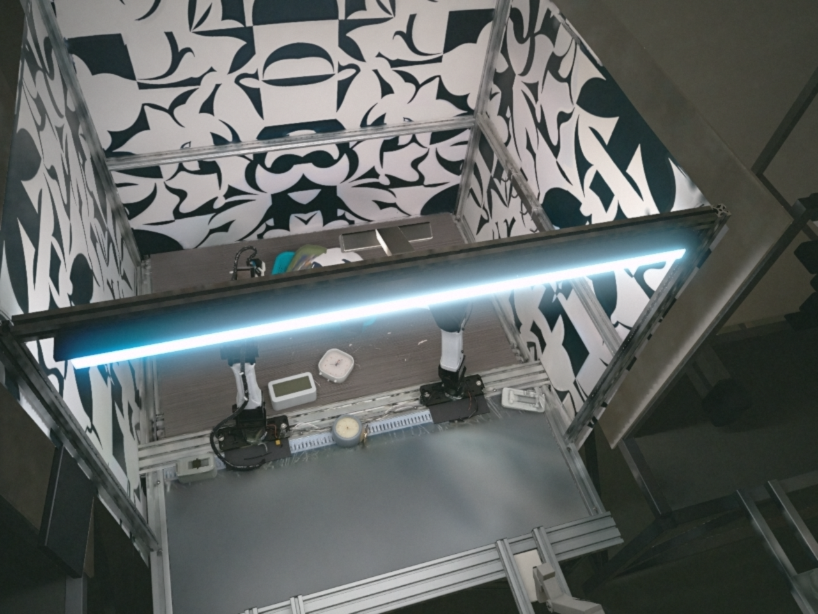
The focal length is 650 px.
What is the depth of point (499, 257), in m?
1.10
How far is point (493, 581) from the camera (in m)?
1.71
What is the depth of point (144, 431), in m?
1.91
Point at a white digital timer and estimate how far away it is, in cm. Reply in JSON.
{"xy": [291, 385], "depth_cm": 192.9}
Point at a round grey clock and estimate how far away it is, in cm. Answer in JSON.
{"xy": [344, 432], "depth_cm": 186.5}
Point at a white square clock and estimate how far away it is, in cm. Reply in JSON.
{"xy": [339, 361], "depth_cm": 201.0}
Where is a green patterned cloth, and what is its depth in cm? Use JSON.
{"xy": [296, 263], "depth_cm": 214.3}
